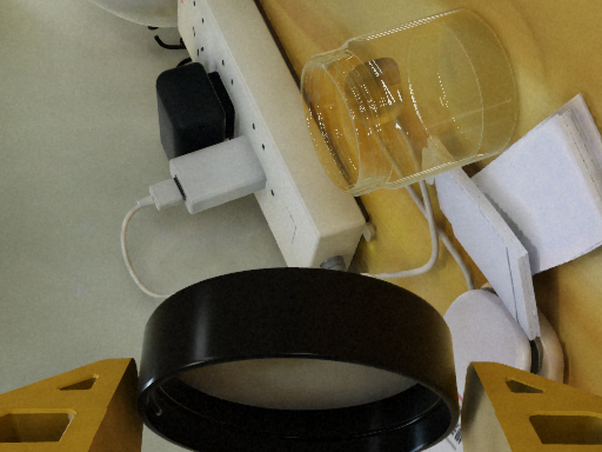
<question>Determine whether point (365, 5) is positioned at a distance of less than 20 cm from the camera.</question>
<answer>Nope.</answer>
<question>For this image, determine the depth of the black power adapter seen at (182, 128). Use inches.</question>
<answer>About 18.3 in.</answer>
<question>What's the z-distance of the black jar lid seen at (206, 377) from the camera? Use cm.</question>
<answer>About 14.7 cm.</answer>
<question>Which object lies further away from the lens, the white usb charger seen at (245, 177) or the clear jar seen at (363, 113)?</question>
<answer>The white usb charger.</answer>
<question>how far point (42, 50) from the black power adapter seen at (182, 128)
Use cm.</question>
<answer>About 27.5 cm.</answer>
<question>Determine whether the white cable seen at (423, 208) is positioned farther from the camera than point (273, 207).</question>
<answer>Nope.</answer>
